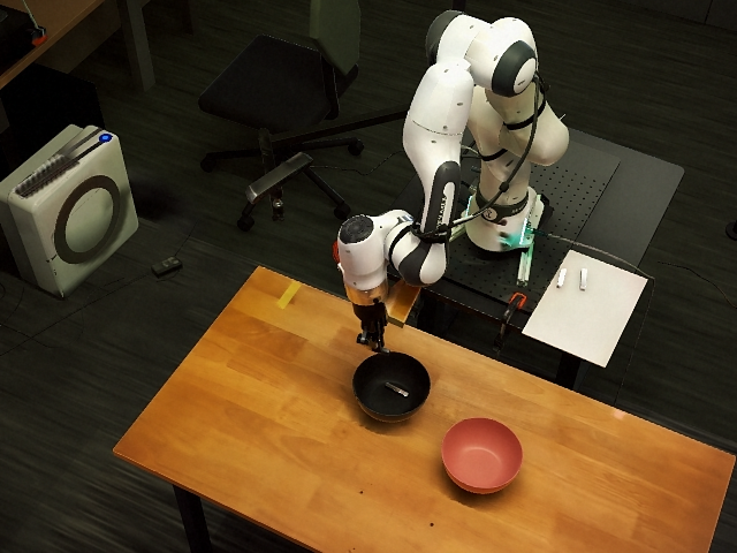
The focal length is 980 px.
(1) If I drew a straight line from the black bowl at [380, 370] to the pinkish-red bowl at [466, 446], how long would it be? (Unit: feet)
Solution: 0.9
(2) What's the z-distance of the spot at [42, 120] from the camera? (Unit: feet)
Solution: 11.4
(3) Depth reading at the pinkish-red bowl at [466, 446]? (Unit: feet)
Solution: 6.9
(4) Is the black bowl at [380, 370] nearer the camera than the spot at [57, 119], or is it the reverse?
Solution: black bowl at [380, 370]
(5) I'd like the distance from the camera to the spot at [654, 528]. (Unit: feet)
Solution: 6.6
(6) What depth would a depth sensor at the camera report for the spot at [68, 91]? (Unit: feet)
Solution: 11.3
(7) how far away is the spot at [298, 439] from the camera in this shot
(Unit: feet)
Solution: 7.0
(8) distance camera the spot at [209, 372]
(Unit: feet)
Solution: 7.4
